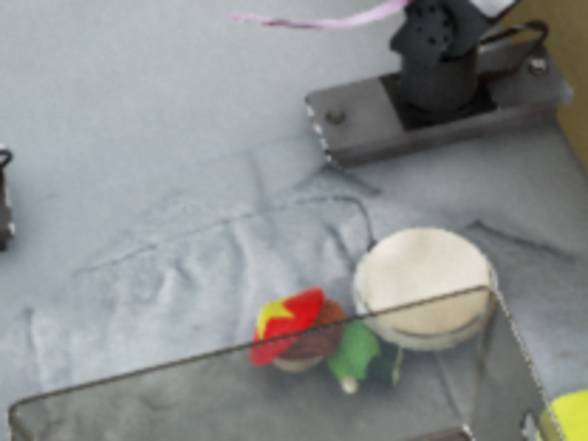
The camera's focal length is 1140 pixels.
**i need the depth for the grey clear storage box at (439, 374)**
71.6cm.

**Work out how far the spot at pixel (436, 94) is from the camera's viewpoint.**
91.6cm.

**Okay, the spot at pixel (465, 114) versus the spot at pixel (383, 292): which one's closer to the camera?**
The spot at pixel (383, 292).

**Please report the distance between the lens and the spot at pixel (518, 122).**
95.5cm.

**How far from the camera would you say the spot at pixel (484, 106) is?**
94.1cm.

**What's the depth of the spot at pixel (436, 139) in this frame?**
94.4cm.

